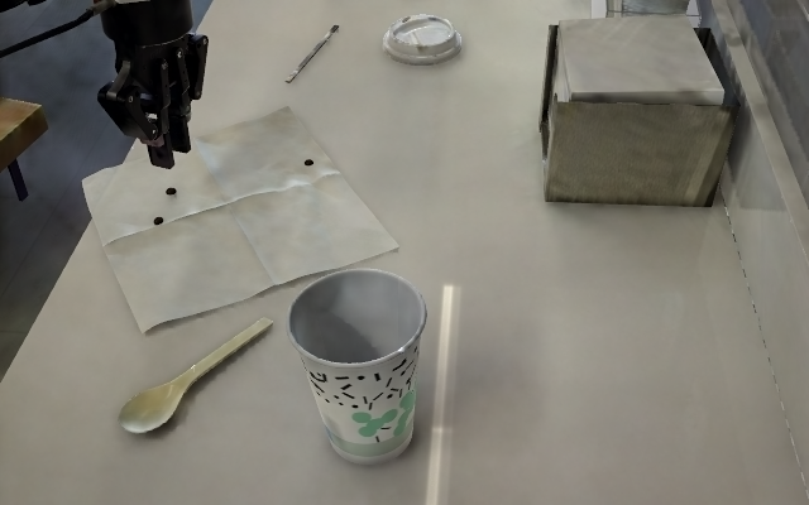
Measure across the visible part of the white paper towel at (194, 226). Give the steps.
Actual size ≈ 23.1 cm
Edge pixels: (107, 256), (342, 177)
Size in pixels = √((342 − 107)² + (256 − 177)²) = 248 px
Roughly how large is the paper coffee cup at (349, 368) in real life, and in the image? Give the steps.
Actual size ≈ 13.2 cm
Edge pixels: (339, 454), (362, 269)
Size in pixels = √((362 − 339)² + (454 − 269)²) = 186 px
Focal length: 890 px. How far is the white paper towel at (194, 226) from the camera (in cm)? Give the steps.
Depth = focal length × actual size ÷ size in pixels = 890 × 23.1 ÷ 248 = 82.9 cm
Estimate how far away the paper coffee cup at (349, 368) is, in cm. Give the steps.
Depth = focal length × actual size ÷ size in pixels = 890 × 13.2 ÷ 186 = 63.2 cm
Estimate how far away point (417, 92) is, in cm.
99.2
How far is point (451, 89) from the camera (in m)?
1.00
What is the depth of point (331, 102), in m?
0.98
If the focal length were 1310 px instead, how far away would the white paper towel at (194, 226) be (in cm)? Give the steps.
Depth = focal length × actual size ÷ size in pixels = 1310 × 23.1 ÷ 248 = 122.0 cm
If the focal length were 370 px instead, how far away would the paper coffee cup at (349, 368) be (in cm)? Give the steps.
Depth = focal length × actual size ÷ size in pixels = 370 × 13.2 ÷ 186 = 26.3 cm
